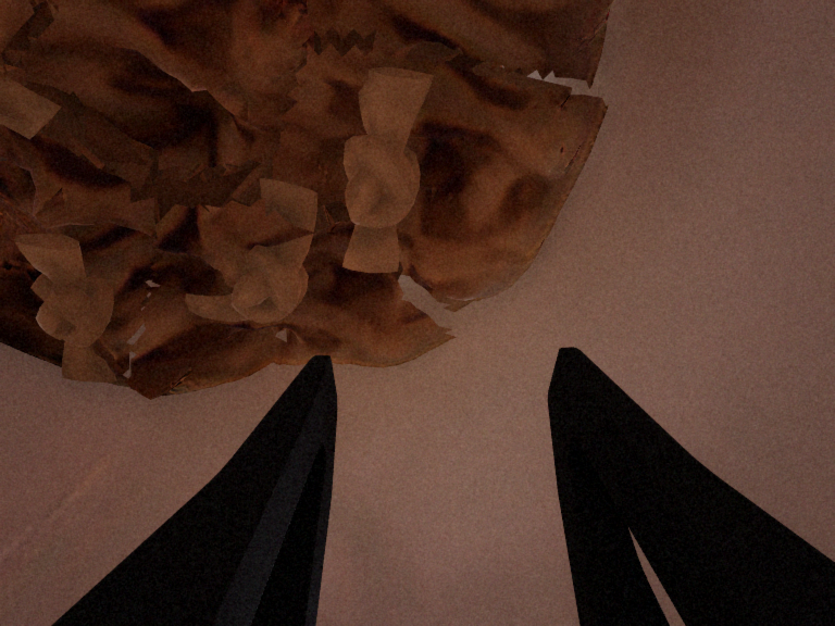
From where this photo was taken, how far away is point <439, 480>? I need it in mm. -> 182
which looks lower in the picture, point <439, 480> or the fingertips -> point <439, 480>
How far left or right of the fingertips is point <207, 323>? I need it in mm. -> left: 88
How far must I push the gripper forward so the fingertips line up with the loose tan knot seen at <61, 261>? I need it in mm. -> 73
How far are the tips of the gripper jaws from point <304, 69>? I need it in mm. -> 88
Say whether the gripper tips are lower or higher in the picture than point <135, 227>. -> lower
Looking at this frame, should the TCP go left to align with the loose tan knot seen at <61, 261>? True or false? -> true
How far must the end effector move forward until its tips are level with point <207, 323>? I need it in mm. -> 89
